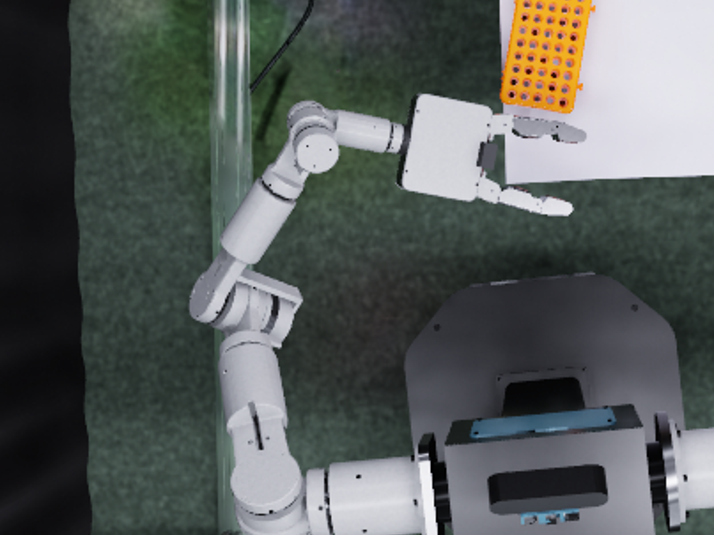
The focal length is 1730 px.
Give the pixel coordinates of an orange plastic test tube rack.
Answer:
[544, 25]

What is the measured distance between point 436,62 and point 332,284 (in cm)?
50.9

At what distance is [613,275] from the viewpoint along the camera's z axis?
3.555 m

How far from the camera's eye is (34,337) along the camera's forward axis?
10.882ft

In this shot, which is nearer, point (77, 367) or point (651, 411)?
point (651, 411)

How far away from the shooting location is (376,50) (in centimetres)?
358.6

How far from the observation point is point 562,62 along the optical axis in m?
2.921

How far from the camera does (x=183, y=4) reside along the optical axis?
362.4 cm

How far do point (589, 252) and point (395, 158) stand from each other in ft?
1.455

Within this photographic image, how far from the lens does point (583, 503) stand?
7.445ft

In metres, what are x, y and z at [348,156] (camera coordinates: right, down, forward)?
(-0.018, -0.231, 3.601)

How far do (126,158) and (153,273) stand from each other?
25.0 cm

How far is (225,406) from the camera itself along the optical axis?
2.618 m

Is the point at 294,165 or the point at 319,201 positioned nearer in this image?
the point at 294,165

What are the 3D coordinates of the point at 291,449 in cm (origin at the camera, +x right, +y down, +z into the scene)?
(-13.8, 38.3, 363.8)

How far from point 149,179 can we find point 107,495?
2.227 feet

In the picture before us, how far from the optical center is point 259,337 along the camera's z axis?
269.4cm

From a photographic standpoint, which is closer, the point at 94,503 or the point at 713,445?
the point at 713,445
